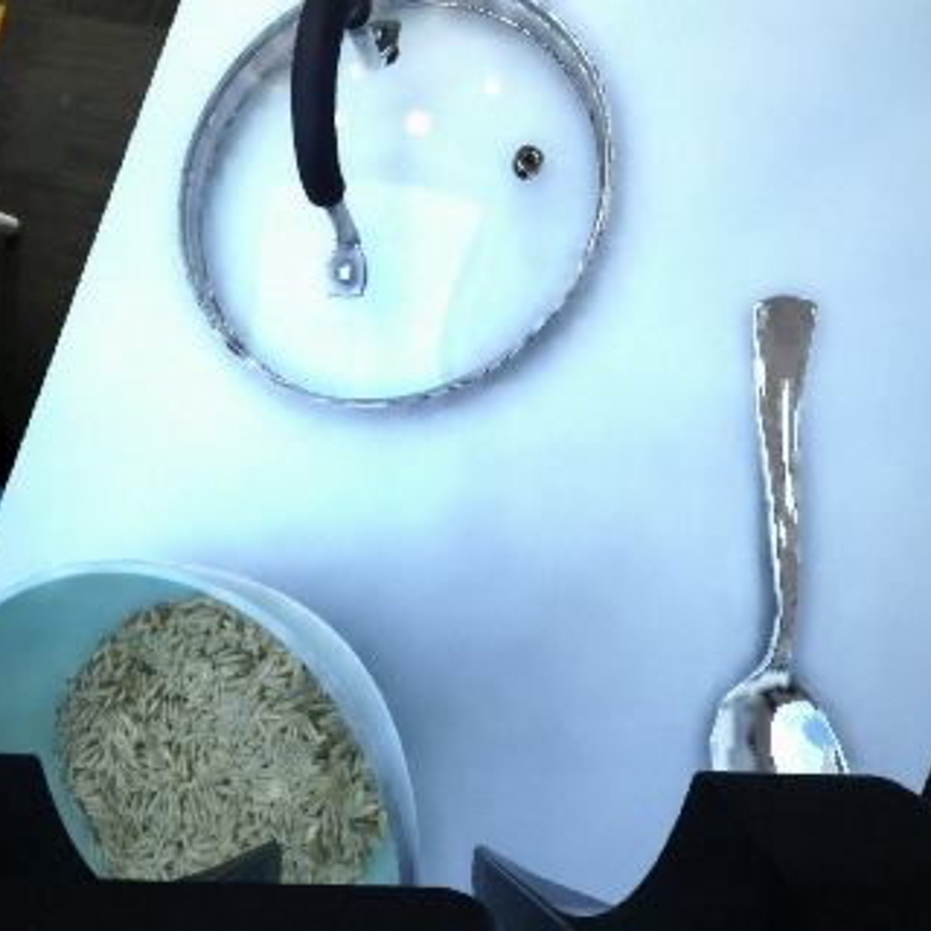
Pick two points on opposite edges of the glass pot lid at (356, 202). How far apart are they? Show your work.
Actual span: about 16.4 cm
Endpoints: (178, 202), (610, 202)
Span in pixels = 610 - 178 = 432 px
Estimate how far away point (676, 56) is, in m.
0.172
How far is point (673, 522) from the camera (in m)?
0.163
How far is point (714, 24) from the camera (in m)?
0.170
